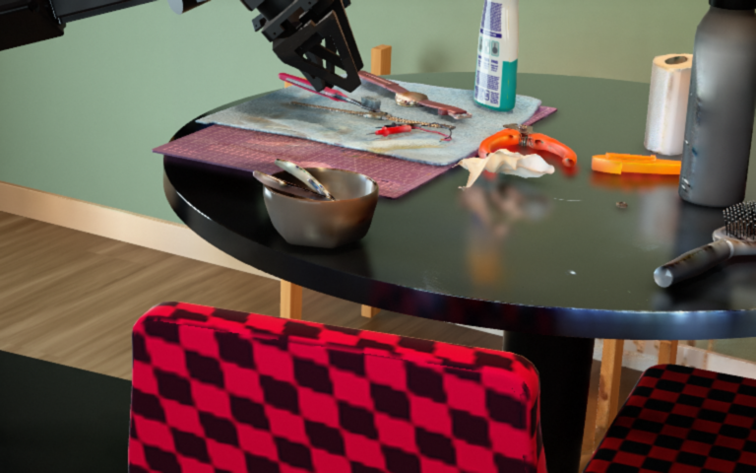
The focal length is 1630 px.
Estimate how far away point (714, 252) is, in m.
1.49
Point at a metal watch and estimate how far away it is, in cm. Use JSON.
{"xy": [381, 116], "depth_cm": 192.0}
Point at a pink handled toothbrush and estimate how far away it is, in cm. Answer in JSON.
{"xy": [373, 102], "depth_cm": 179.5}
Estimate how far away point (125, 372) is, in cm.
306.7
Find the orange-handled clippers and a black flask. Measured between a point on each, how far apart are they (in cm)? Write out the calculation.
Orange-handled clippers: pixel (541, 142), depth ≈ 185.0 cm
Black flask: pixel (724, 139), depth ≈ 165.2 cm
Difference in the image plane ≈ 16.5 cm
Depth difference = 185.0 - 165.2 = 19.8 cm
Straight-line distance = sqrt(difference in the image plane^2 + depth difference^2) = sqrt(16.5^2 + 19.8^2) = 25.8 cm
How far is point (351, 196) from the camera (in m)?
1.56
